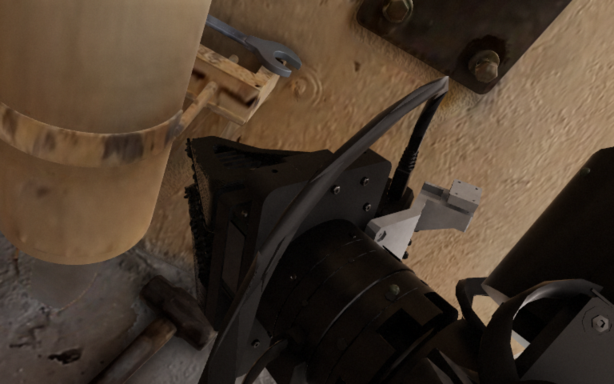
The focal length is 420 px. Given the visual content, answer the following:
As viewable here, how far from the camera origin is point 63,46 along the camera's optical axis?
173 millimetres

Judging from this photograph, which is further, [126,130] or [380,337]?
[126,130]

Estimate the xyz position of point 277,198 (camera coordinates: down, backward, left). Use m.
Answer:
(0.002, -0.137, 0.010)

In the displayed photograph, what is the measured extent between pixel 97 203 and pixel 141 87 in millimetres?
88

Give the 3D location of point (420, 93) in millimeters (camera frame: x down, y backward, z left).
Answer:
(-33, -140, -38)

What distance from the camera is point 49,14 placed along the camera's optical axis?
0.16m

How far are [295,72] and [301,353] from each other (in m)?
0.25

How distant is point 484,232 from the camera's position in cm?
41.1

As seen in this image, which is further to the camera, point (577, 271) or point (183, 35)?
point (183, 35)

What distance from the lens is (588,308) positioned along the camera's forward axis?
89mm

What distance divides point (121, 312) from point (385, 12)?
0.45 meters

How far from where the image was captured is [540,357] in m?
0.09

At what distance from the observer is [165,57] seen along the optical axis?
0.646ft

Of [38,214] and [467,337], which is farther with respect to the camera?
[38,214]

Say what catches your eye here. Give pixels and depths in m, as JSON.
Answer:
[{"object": "blue-grey wrench", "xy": [274, 50], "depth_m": 0.310}, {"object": "wooden handled hammer", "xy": [158, 294], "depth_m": 0.504}, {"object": "protruding hex bolt", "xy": [484, 66], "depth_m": 0.279}, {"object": "beige pipe bracket", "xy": [242, 99], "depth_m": 0.289}]

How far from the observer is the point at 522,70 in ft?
0.99

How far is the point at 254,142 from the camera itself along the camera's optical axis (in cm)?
39.3

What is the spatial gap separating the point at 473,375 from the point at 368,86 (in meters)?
0.27
